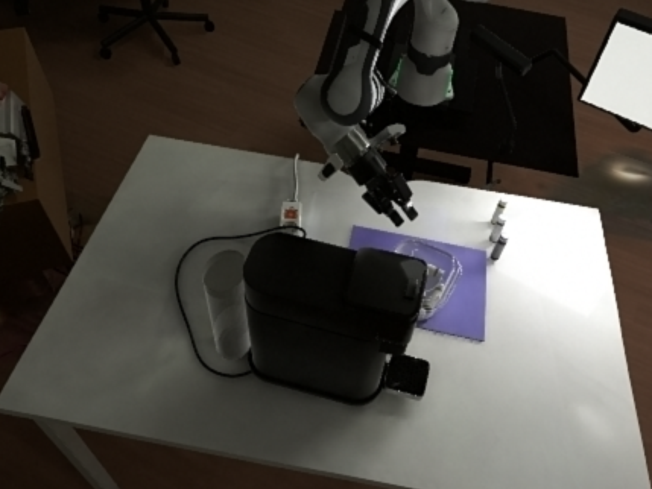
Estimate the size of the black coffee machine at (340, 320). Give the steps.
True span ≈ 27.3 cm
Endpoints: (244, 299), (411, 337)
Span in pixels = √((411 − 244)² + (337 − 299)²) = 171 px
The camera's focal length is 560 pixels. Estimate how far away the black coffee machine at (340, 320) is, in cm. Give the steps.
Depth = focal length × true span / span in pixels = 560 × 27.3 / 171 = 89.4 cm
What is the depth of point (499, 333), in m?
1.20
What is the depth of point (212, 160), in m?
1.45
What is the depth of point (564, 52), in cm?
190.3
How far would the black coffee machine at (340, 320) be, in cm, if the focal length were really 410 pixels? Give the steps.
Depth = focal length × true span / span in pixels = 410 × 27.3 / 171 = 65.5 cm
